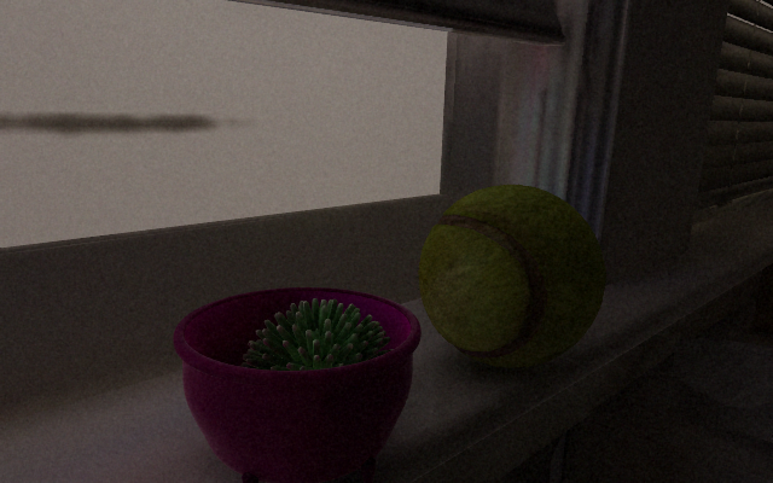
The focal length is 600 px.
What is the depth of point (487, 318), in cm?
18.2
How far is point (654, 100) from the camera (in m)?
0.306
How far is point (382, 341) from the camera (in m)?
0.141
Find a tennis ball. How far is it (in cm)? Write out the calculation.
Position in the image: (510, 300)
Opposite edges: (439, 220), (585, 332)
Apparent span = √((585 − 439)² + (332 − 220)²) = 184 px
True span ≈ 5.9 cm
Depth = focal length × true span ÷ apparent span = 600 × 5.9 ÷ 184 = 19.2 cm
